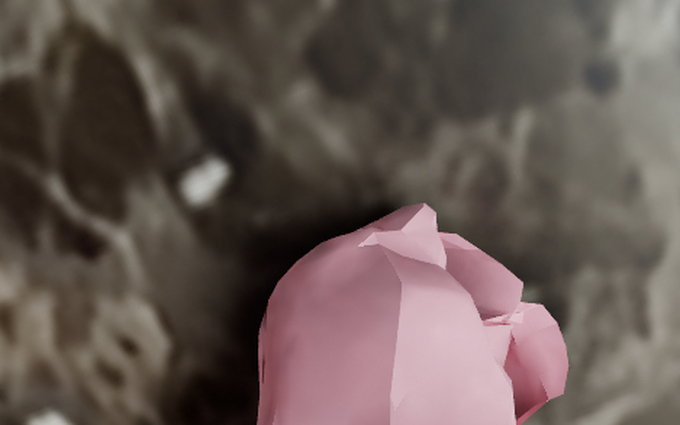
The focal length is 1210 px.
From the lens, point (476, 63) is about 9.7 cm away.
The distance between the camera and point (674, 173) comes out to 10.0 cm.
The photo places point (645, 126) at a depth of 9.9 cm.
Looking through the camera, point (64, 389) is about 10.6 cm away.
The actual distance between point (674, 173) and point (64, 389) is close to 5.6 cm.
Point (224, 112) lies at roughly 9.8 cm from the camera.
